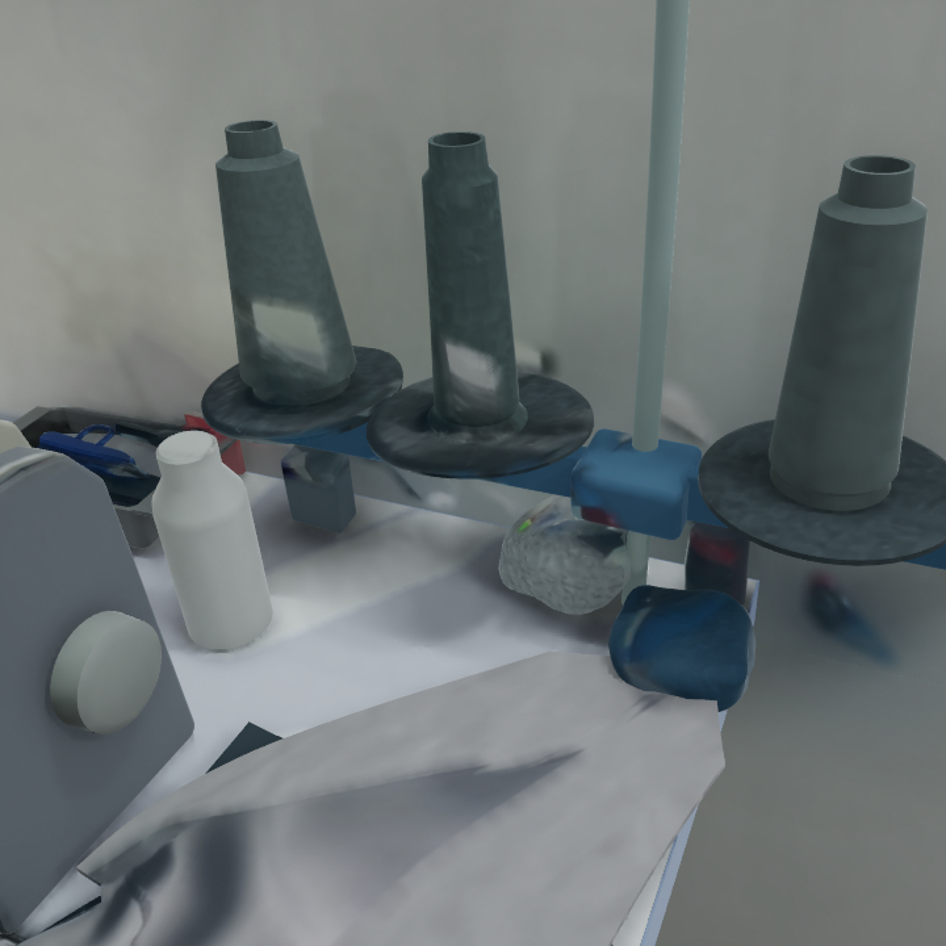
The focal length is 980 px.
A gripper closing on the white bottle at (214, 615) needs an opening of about 5.7 cm.
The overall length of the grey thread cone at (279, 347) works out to 17.8 cm.
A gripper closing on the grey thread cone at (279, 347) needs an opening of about 6.3 cm.
